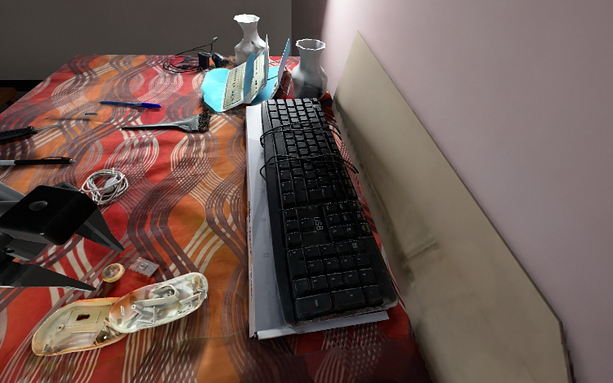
Measured from the camera, the spot at (384, 209) is 36 centimetres away.
The camera sees the cream mouse shell near (79, 335) at a depth of 27 centimetres.
Measured in 3D, the distance from the blue white panel near (221, 90) to the black keyboard near (326, 202) is 48 centimetres.
The camera sees the black keyboard near (326, 202) at a depth of 36 centimetres.
Out of the spot at (546, 310) and the blue white panel near (221, 90), closest to the camera is the spot at (546, 310).
The spot at (264, 65) sits 63 centimetres from the camera.
A string stretched from the cream scroll wheel near (115, 274) to the cream mouse shell near (79, 335) would measure 7 centimetres.
From the white mouse shell near (176, 295) to the cardboard sheet near (484, 314) it is 33 centimetres.
